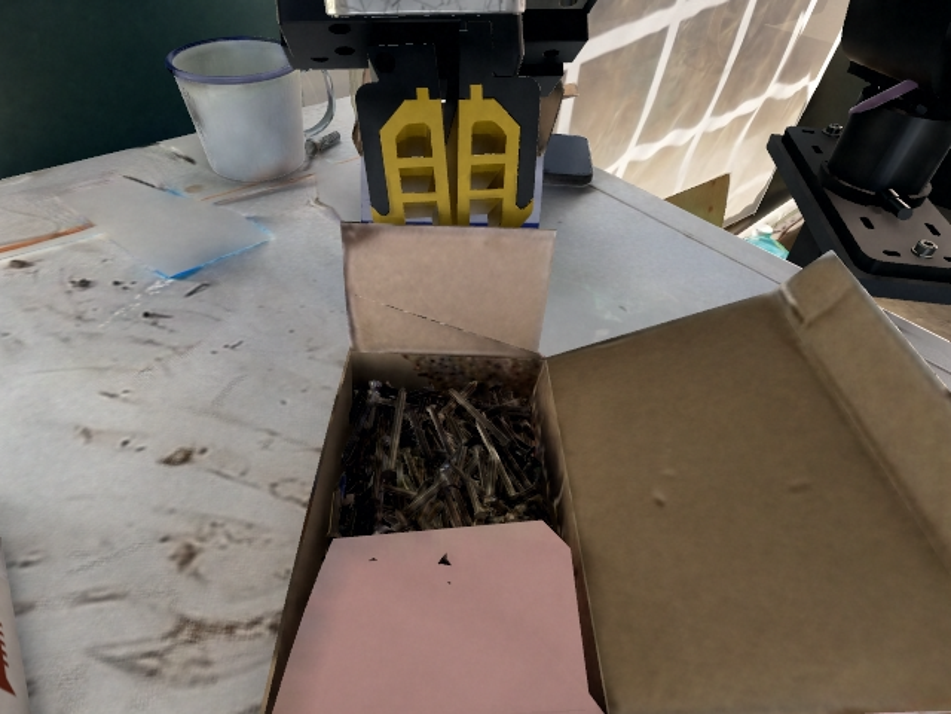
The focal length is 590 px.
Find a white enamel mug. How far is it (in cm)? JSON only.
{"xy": [219, 94], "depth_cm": 38.1}
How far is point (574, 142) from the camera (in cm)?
48.3
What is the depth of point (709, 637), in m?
0.14
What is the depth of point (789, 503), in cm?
15.7
